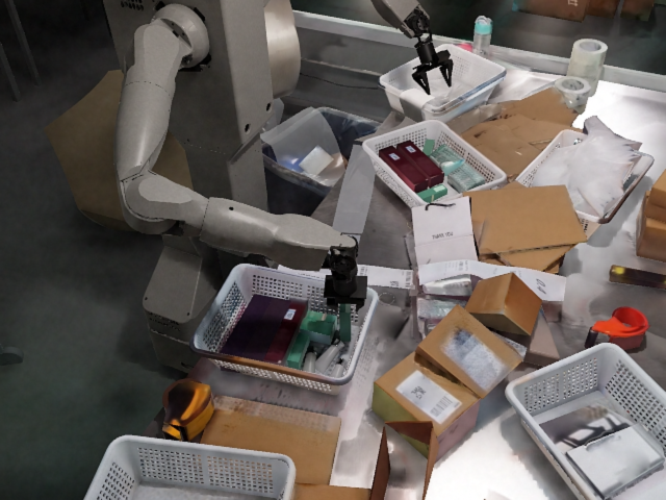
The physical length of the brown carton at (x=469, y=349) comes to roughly 0.2 m.
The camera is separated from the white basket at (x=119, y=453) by 1.4 m.
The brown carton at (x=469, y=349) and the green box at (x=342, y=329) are 0.3 m apart.
